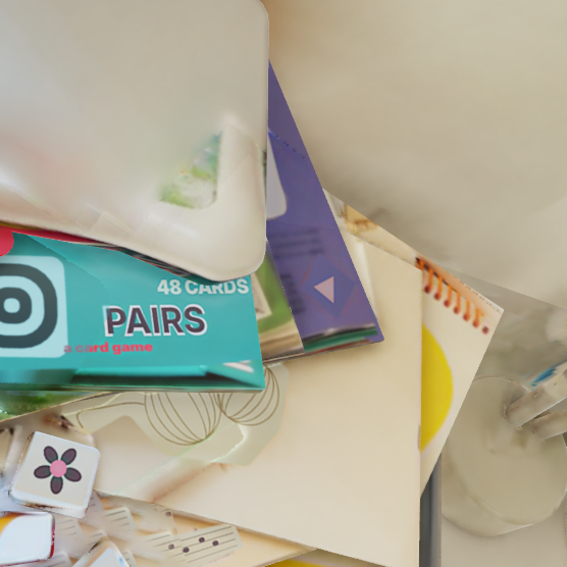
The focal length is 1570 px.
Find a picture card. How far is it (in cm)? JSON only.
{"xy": [57, 475], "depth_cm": 67.2}
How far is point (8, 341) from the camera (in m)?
0.668
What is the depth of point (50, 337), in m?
0.676
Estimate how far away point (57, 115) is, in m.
0.704
